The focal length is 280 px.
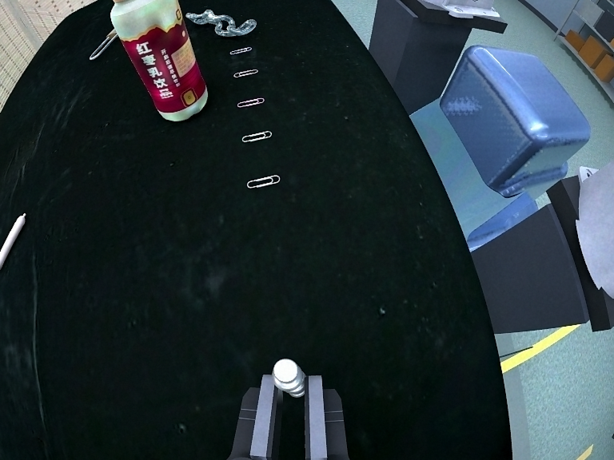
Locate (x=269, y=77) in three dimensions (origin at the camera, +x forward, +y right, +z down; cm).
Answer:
(28.0, -4.2, -17.0)

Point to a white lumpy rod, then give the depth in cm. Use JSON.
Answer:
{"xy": [286, 374], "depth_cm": 7.5}

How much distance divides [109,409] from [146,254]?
0.140 meters

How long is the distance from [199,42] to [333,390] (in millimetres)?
422

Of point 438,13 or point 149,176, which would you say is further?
point 438,13

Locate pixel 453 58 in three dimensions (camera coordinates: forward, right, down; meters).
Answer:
(0.449, 0.301, -0.351)

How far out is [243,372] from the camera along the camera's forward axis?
178 millimetres

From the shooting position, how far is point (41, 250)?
8.14 inches

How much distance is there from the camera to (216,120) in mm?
257

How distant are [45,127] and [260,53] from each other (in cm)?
33.9

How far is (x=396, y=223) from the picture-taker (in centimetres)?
21.9

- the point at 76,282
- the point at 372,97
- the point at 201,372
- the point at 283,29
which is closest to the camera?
the point at 201,372

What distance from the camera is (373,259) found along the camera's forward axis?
20.8 centimetres

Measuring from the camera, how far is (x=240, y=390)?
17.3cm

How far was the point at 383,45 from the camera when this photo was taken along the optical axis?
48.6cm

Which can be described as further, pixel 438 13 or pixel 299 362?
pixel 438 13

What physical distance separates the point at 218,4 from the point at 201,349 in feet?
1.698

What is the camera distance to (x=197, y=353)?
182 millimetres
